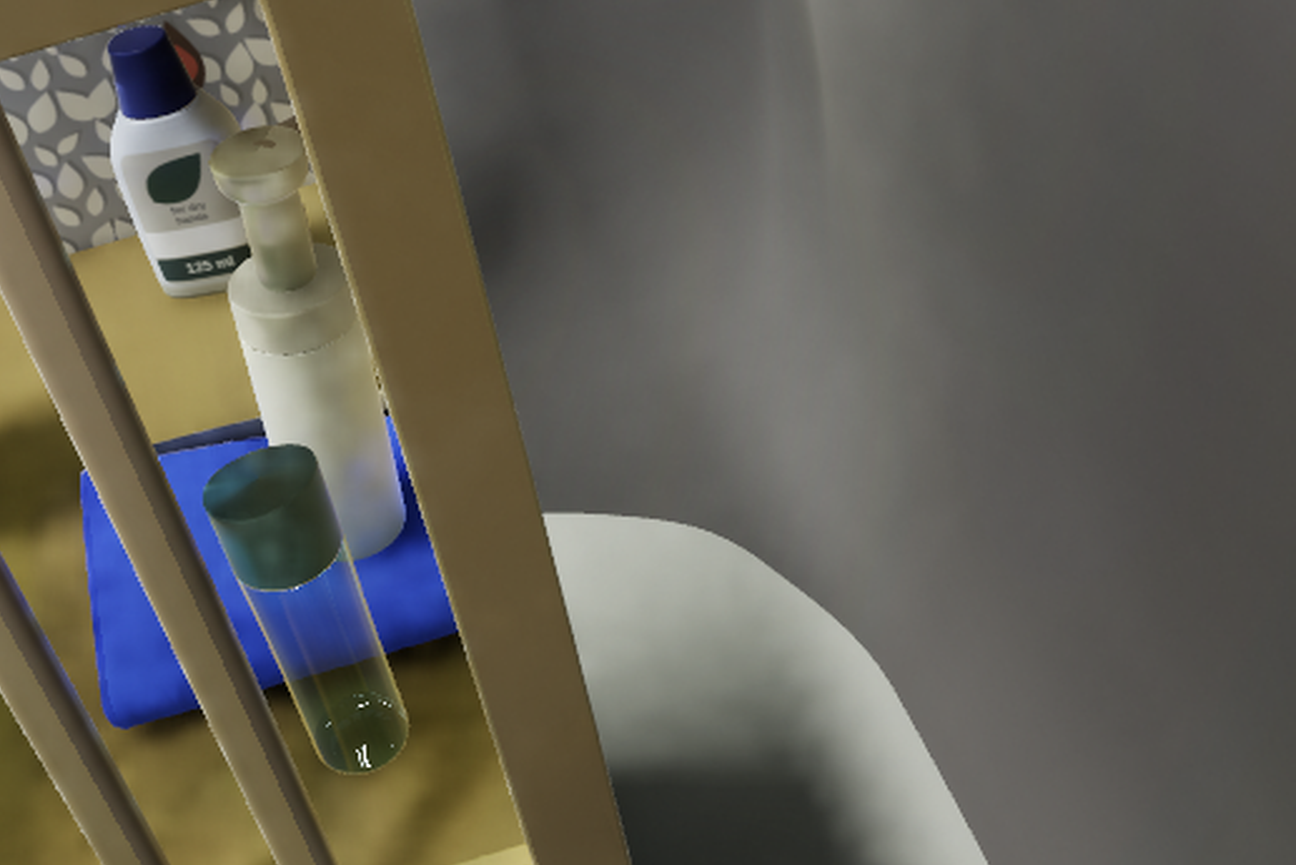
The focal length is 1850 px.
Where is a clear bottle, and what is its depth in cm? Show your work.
Location: (332, 645)
Edge pixels: (288, 684), (380, 645)
Span in the image = √((380 - 288)² + (684 - 645)²) = 100 px
Real span ≈ 3.5 cm
Distance = focal length × real span / span in the image = 1850 × 3.5 / 100 = 64.8 cm
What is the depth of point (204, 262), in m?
0.889
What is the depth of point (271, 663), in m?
0.694
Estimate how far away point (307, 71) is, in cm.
40.3
